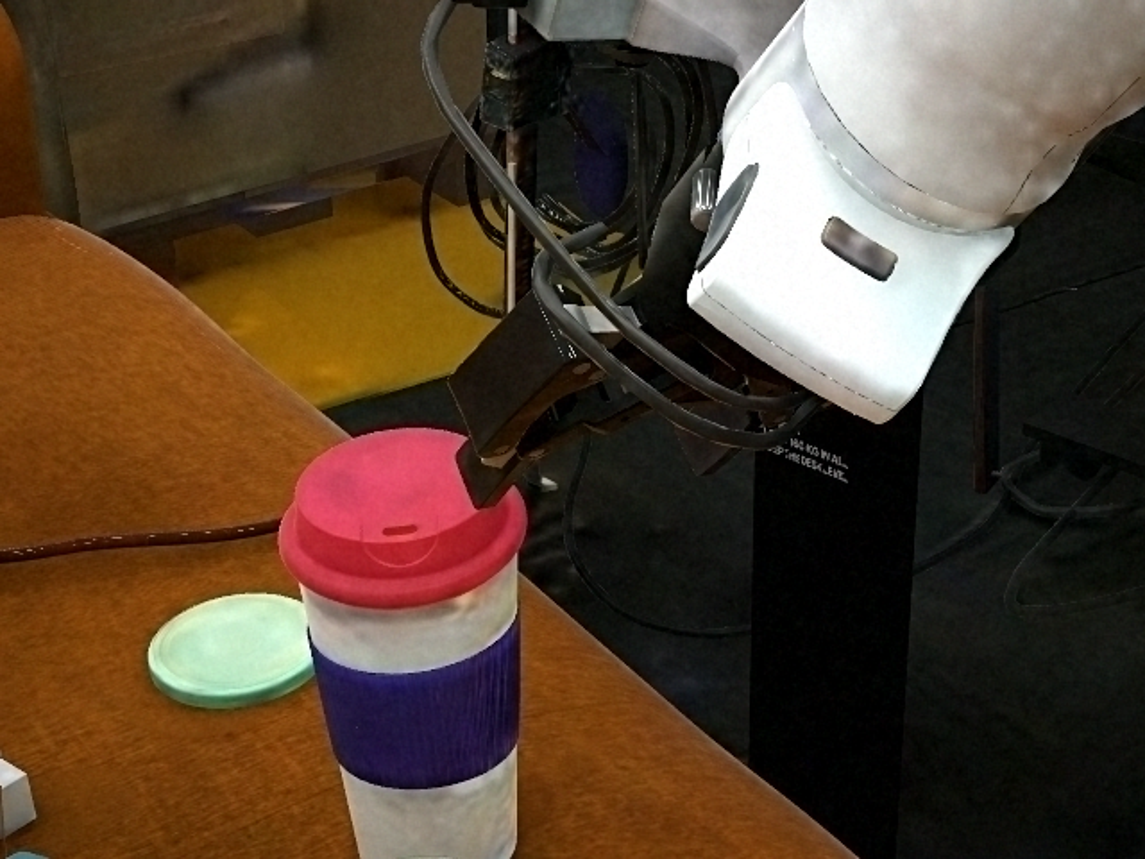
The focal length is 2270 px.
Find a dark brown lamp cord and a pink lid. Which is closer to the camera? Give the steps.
Dark brown lamp cord: at (120, 543), depth ≈ 115.1 cm
Pink lid: at (347, 544), depth ≈ 84.9 cm
Depths: 84.9 < 115.1
Closer: pink lid
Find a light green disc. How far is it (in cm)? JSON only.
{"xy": [201, 670], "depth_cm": 106.5}
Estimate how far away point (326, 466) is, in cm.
89.0
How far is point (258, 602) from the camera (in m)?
1.11
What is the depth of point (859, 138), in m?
0.60
